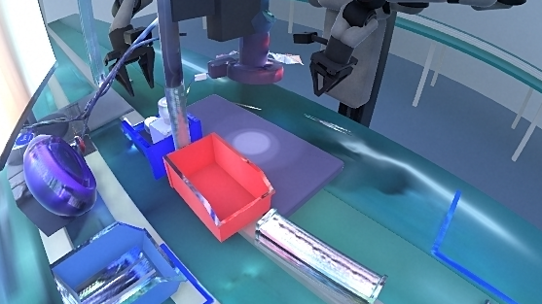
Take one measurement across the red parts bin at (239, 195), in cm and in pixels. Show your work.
True size ≈ 12.0 cm
Edge pixels: (189, 206), (245, 157)
Size in the image = √((245 − 189)² + (206 − 157)²) = 74 px
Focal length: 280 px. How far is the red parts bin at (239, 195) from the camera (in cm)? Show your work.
Depth = focal length × true size ÷ size in the image = 280 × 12.0 ÷ 74 = 45.4 cm
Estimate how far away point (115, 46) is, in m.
0.468
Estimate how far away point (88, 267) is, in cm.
30.6
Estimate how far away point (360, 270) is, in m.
0.322
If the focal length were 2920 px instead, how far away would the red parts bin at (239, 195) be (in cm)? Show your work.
Depth = focal length × true size ÷ size in the image = 2920 × 12.0 ÷ 74 = 473.5 cm
